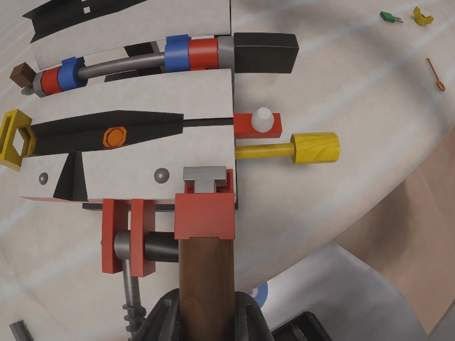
Tell me how much farther the gripper must advance to line up with the brown block at <21, 71>. [centimetres] Round it. Answer: 4 centimeters
how far forward must the claw go to be level with the black rectangular block at <250, 54>
[centimetres] Round it. Answer: 5 centimeters
how far left or right do the fingers have to go to be in line with the black rectangular block at <250, 54>
[centimetres] Round it. Answer: right 2 centimeters
Which way is the brown block at <21, 71> from the gripper, left or right? Answer: left
Figure out if the end effector must move up or down in its own image frame to point at the brown block at <21, 71>. Answer: up
